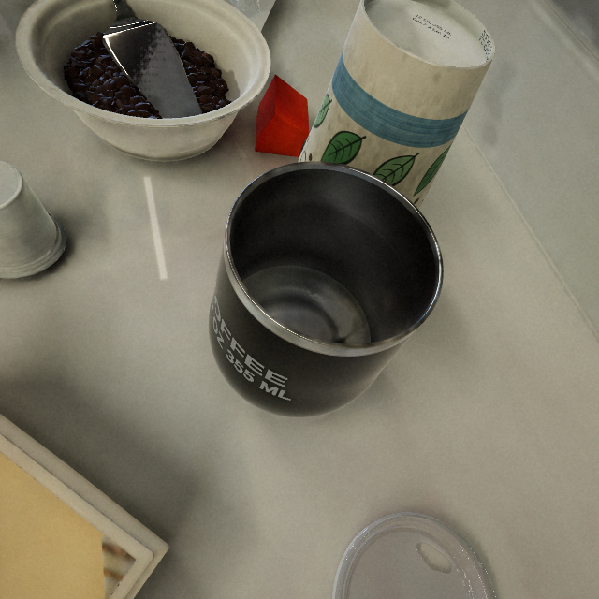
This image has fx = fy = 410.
Checking: how far is the red block @ column 287, row 130 from my camera right now? [mm]
around 302 millimeters
How far are the metal serving utensil @ column 168, row 85 and the black tumbler @ column 284, row 290 from each other? [mm]
around 178 millimeters
Quick one: the black tumbler @ column 284, row 290 nearer the lens than the metal serving utensil @ column 168, row 85?
yes
